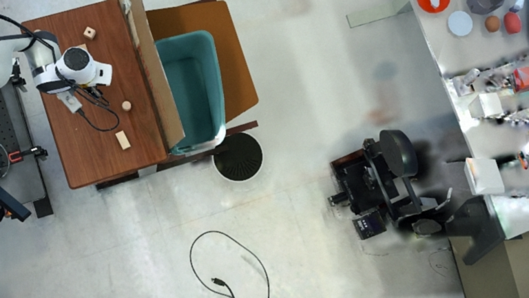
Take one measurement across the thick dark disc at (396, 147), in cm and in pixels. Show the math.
Actual size ≈ 19.0 cm
Opposite edges: (391, 129), (406, 176)
Size in the image = sqrt((406 - 391)^2 + (176 - 129)^2) = 49 px
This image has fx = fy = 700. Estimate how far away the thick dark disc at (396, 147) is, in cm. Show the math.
Distance from the camera = focal length * actual size / size in the image = 700 * 19.0 / 49 = 271.4 cm
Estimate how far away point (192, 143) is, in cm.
256.6
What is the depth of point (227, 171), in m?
3.181
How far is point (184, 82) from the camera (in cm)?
258.6
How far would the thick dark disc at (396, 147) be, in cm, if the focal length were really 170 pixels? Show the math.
Distance from the camera = focal length * actual size / size in the image = 170 * 19.0 / 49 = 65.9 cm
